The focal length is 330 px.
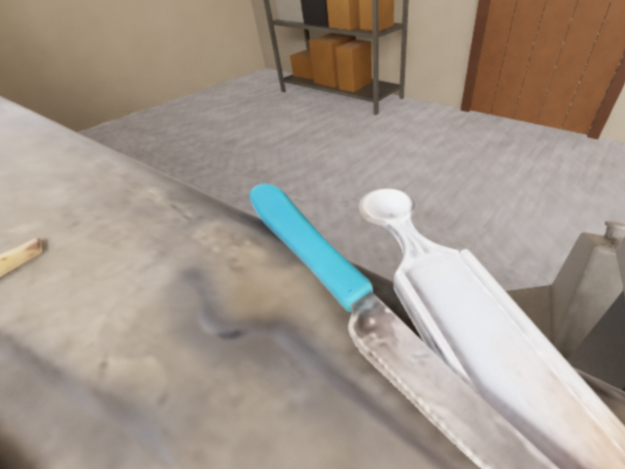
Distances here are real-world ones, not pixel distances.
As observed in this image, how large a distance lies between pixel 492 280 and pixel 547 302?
64.1 centimetres

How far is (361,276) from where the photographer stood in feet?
0.41

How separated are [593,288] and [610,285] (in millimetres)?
23

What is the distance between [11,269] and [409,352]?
182 mm

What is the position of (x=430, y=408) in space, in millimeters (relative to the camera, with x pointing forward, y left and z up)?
(85, -34, -49)

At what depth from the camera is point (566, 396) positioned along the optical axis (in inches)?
3.22

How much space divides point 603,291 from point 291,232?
567 millimetres

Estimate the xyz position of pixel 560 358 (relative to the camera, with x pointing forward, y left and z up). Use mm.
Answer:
(87, -77, -39)

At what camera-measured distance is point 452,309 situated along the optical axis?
11.2 centimetres

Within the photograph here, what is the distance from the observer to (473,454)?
7.3 centimetres

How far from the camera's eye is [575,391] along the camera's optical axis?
8.1 centimetres

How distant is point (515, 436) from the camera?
73 millimetres

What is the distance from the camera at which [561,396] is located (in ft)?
0.27

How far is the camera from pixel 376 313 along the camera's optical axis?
0.374 ft

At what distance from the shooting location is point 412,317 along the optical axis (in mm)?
116

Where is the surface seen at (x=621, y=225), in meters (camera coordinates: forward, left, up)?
(0.461, -0.511, 0.015)
